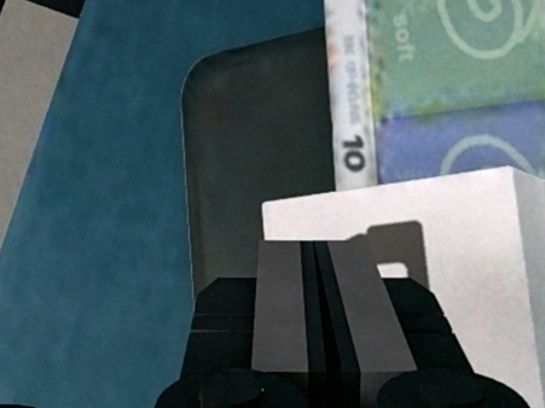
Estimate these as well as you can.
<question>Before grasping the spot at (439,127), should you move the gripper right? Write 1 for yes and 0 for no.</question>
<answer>1</answer>
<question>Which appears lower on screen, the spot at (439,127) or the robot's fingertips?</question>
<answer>the robot's fingertips</answer>
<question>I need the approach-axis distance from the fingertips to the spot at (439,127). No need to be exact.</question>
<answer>14 centimeters</answer>
